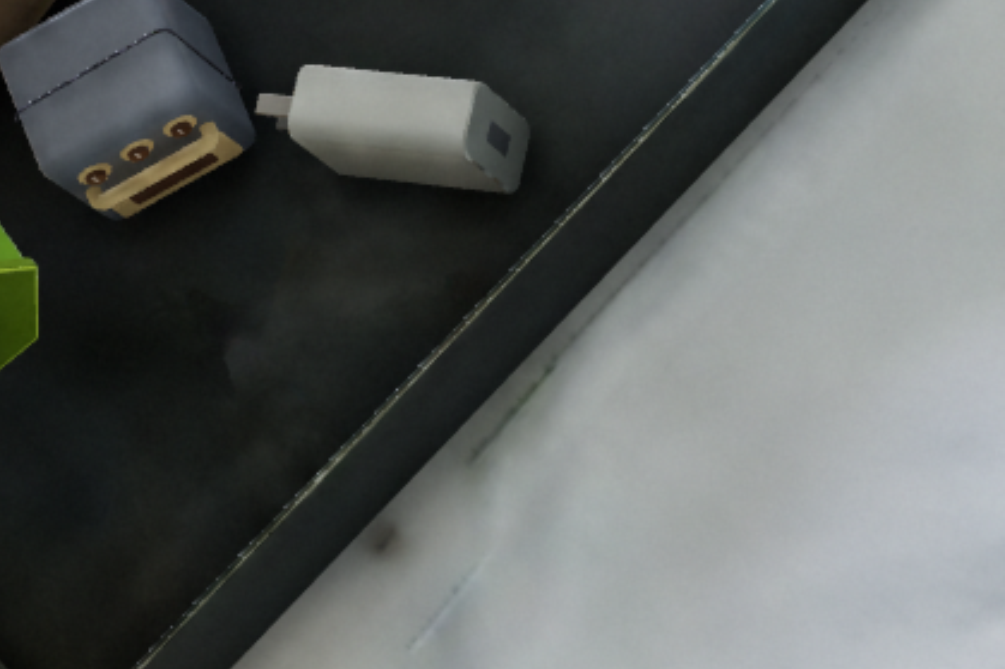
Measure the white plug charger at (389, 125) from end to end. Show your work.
Physical span: about 6.3 cm
Edges: (256, 110), (527, 141)
Apparent span = sqrt((527 - 256)^2 + (141 - 110)^2) = 273 px
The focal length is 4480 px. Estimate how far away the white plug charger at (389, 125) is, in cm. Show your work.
Distance = focal length * physical span / apparent span = 4480 * 6.3 / 273 = 103.4 cm
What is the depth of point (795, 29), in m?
1.00
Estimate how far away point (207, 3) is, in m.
1.09
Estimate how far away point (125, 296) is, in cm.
107.3
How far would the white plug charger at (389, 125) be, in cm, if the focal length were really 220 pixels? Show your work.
Distance = focal length * physical span / apparent span = 220 * 6.3 / 273 = 5.1 cm
